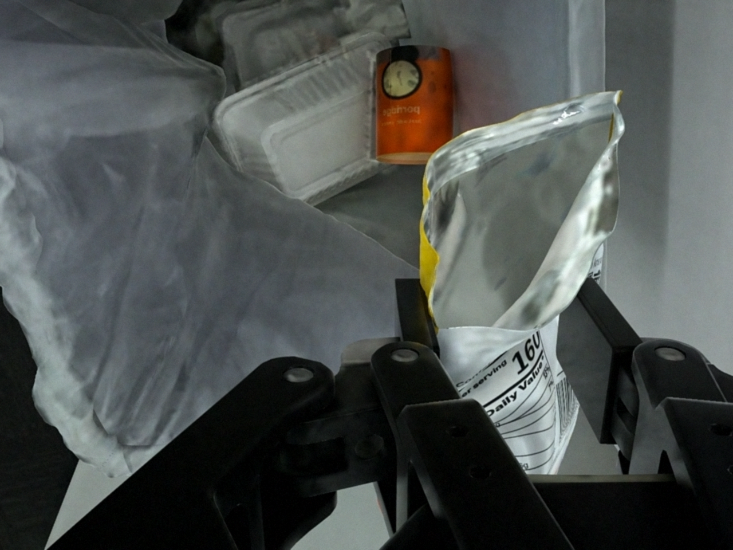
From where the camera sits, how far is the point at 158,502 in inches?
3.47

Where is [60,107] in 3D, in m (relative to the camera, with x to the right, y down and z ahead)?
(-0.199, -0.109, 0.459)

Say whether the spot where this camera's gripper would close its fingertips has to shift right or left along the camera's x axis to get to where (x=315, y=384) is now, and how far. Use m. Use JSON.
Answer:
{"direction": "left", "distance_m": 0.038}

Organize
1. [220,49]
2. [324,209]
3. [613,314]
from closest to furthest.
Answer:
1. [613,314]
2. [324,209]
3. [220,49]

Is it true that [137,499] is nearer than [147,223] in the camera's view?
Yes

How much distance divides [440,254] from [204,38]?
797 mm

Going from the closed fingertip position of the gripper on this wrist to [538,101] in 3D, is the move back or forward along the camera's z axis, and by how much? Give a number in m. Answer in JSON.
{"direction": "forward", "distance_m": 0.296}

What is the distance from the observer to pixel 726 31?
43.1cm

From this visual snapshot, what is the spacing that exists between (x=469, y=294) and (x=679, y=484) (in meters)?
0.119

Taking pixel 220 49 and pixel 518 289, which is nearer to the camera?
pixel 518 289

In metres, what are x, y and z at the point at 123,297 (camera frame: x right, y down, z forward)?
(-0.168, 0.015, 0.487)

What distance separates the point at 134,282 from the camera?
1.631ft

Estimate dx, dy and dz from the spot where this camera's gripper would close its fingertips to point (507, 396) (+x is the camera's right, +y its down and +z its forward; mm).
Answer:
(6, 22, 13)

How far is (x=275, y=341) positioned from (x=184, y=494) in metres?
0.435

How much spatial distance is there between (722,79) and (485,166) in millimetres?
330

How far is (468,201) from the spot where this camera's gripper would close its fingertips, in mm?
39

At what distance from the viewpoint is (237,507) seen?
0.101m

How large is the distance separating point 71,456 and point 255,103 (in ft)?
2.914

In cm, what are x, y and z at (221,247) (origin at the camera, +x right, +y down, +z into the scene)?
(-12.4, -2.3, 60.7)

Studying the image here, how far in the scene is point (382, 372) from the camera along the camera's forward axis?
118 millimetres

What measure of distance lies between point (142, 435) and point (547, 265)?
383 mm

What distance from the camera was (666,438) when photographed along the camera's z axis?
0.099 meters

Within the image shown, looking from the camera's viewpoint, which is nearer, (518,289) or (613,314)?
(613,314)

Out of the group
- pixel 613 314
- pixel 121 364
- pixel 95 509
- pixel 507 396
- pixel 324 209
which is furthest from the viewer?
pixel 324 209

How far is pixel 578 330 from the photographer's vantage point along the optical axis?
15.4 centimetres

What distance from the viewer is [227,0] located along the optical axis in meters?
0.877

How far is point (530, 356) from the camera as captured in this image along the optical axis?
0.610 ft
